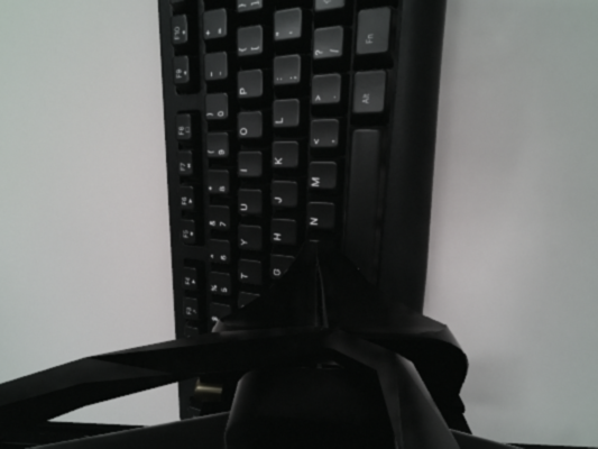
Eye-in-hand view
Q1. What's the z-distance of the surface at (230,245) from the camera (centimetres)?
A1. I'd say 14.9 centimetres.

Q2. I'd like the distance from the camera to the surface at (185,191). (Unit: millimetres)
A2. The depth is 152 millimetres.

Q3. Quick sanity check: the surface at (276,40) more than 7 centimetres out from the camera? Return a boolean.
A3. True

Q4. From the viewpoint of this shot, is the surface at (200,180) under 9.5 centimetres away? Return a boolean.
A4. False

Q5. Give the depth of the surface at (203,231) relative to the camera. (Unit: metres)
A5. The depth is 0.159 metres.

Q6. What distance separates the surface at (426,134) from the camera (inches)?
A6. Looks like 4.7 inches.

